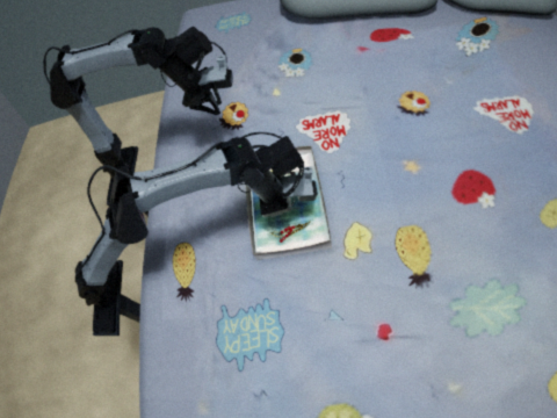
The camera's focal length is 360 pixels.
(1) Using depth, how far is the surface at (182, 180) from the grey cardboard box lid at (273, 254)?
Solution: 31.6 centimetres
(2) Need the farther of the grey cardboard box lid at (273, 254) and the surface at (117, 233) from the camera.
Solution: the grey cardboard box lid at (273, 254)
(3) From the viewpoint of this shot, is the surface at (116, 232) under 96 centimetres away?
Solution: yep
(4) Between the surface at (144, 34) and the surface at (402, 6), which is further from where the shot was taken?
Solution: the surface at (402, 6)
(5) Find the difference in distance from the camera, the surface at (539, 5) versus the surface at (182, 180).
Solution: 51.1 centimetres
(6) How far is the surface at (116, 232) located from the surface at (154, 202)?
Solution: 9.8 centimetres
